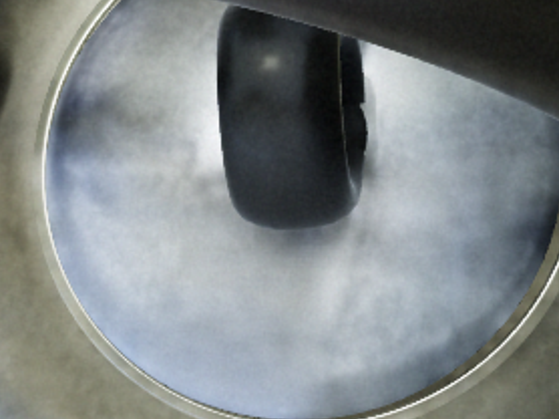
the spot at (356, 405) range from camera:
58.4 cm
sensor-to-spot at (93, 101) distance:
59.8 cm
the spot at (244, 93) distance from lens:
55.7 cm
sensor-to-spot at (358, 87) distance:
58.4 cm
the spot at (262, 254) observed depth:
58.4 cm
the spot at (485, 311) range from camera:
58.5 cm
